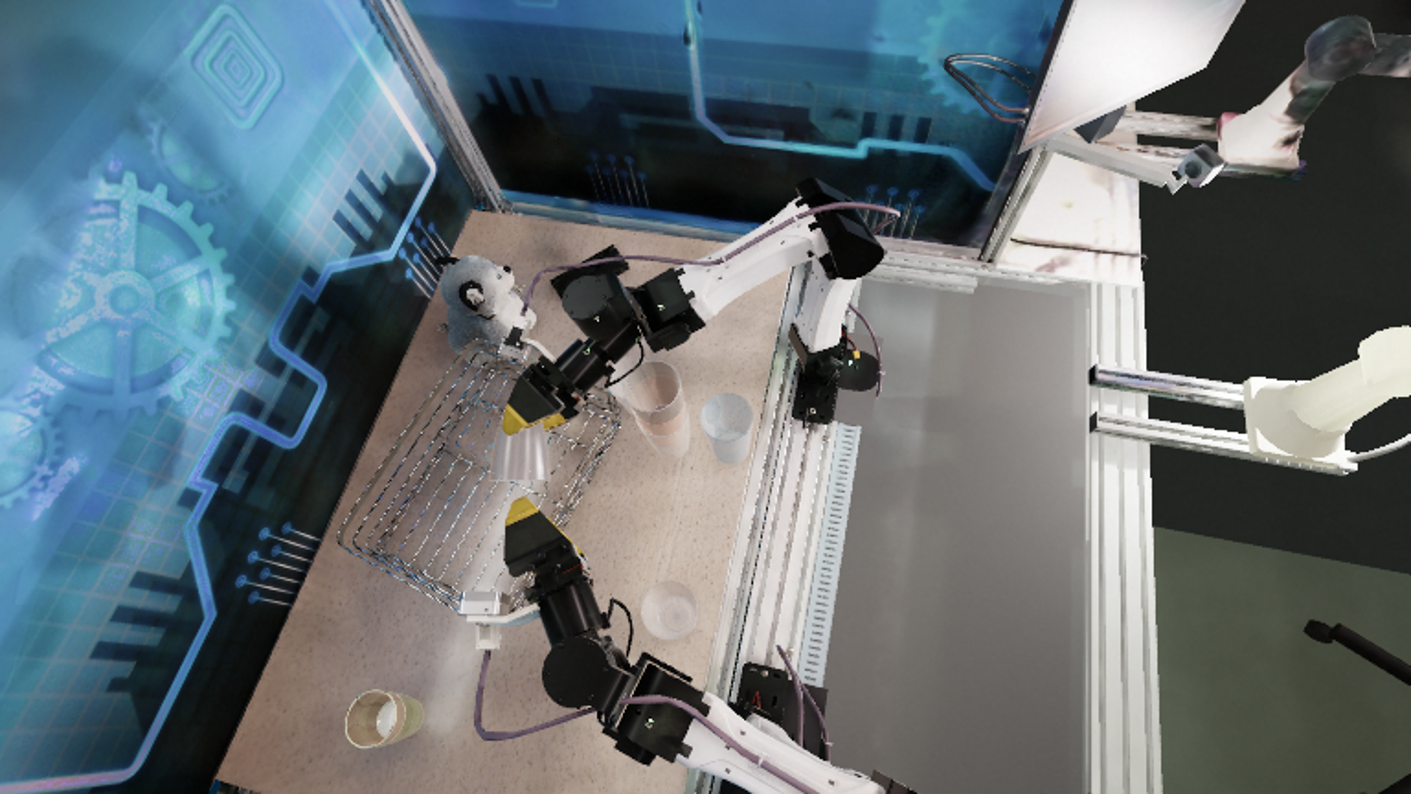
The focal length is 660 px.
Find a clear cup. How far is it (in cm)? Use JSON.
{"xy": [660, 403], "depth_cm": 107.8}
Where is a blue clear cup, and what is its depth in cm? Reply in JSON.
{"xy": [721, 418], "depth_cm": 111.6}
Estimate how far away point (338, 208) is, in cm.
107.4
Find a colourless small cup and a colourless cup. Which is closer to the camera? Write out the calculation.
Colourless small cup: at (680, 603), depth ≈ 104.6 cm
Colourless cup: at (530, 443), depth ≈ 80.6 cm
Comparison: 80.6 < 104.6
Closer to the camera: colourless cup
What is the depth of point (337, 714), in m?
1.030
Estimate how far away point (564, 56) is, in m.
1.097
